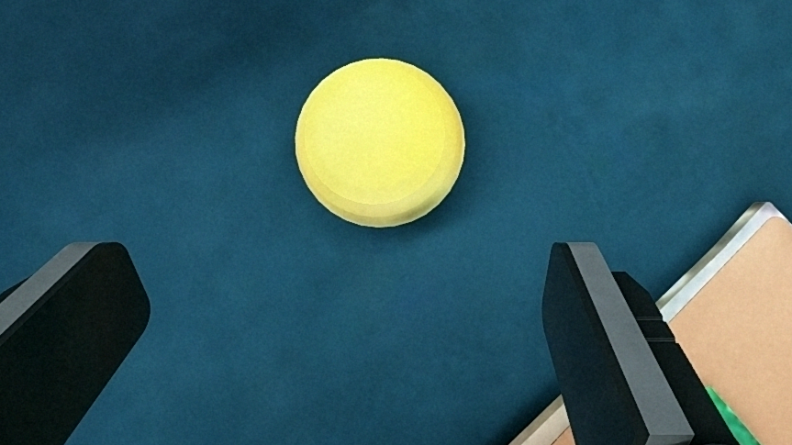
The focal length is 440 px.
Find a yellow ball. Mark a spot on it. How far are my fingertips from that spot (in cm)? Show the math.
Where the fingertips would meet: pixel (345, 263), depth ≈ 9.0 cm
Yellow ball: pixel (384, 109), depth ≈ 11.3 cm
Ahead = object depth - fingertip depth = 11.3 - 9.0 = 2.3 cm
Right of the fingertips ≈ 0.5 cm
Down from the fingertips ≈ -3.5 cm
Straight-line distance = sqrt(ahead^2 + right^2 + down^2) = sqrt(2.3^2 + 0.5^2 + (-3.5)^2) = 4.2 cm
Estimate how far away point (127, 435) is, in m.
0.153
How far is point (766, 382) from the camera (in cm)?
14.8
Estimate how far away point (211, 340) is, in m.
0.156
